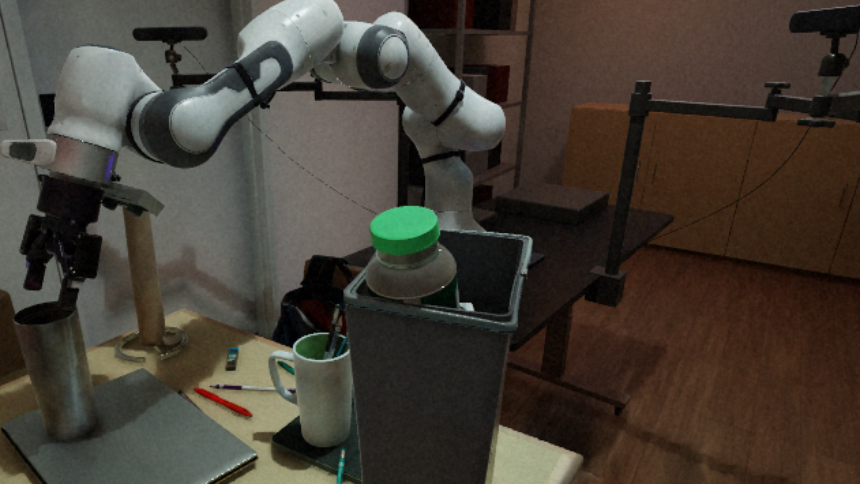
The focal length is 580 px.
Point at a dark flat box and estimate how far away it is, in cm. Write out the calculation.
Pixel: (558, 205)
Opposite edges: (498, 194), (600, 210)
Size in pixels = √((600 − 498)² + (210 − 194)²) = 103 px
Real size ≈ 35.4 cm
Depth = focal length × real size ÷ size in pixels = 580 × 35.4 ÷ 103 = 199.3 cm
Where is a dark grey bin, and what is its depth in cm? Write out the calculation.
Pixel: (447, 460)
Opposite edges: (354, 403), (498, 427)
Size in pixels = √((498 − 354)² + (427 − 403)²) = 146 px
Real size ≈ 13.3 cm
Depth = focal length × real size ÷ size in pixels = 580 × 13.3 ÷ 146 = 52.8 cm
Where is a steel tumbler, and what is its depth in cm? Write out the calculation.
Pixel: (56, 331)
Opposite edges: (42, 302), (75, 437)
Size in pixels = √((75 − 42)² + (437 − 302)²) = 139 px
Real size ≈ 20.3 cm
Depth = focal length × real size ÷ size in pixels = 580 × 20.3 ÷ 139 = 84.7 cm
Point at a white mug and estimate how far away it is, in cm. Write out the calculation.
Pixel: (327, 398)
Opposite edges: (306, 335), (317, 446)
Size in pixels = √((317 − 306)² + (446 − 335)²) = 112 px
Real size ≈ 16.3 cm
Depth = focal length × real size ÷ size in pixels = 580 × 16.3 ÷ 112 = 84.4 cm
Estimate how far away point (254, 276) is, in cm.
267.6
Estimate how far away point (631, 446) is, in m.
2.053
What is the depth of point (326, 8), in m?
0.932
